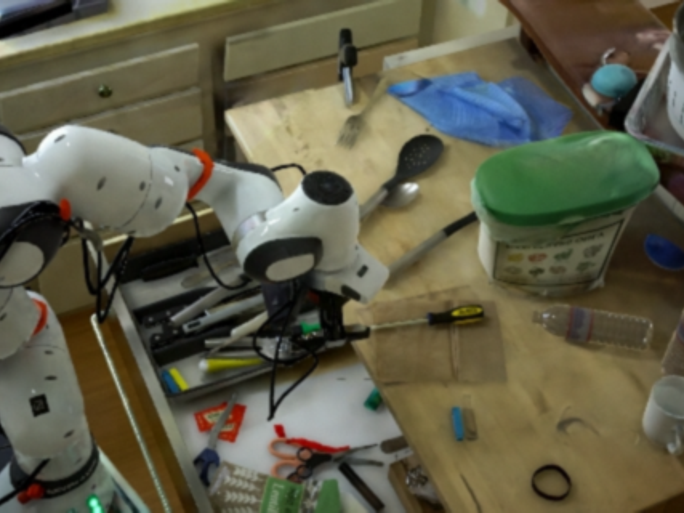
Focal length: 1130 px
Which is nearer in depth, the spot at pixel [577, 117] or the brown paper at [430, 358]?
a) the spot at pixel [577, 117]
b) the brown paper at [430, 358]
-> b
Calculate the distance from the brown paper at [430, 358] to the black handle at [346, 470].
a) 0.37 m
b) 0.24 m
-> b
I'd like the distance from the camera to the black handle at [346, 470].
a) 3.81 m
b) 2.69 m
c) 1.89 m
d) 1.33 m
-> c
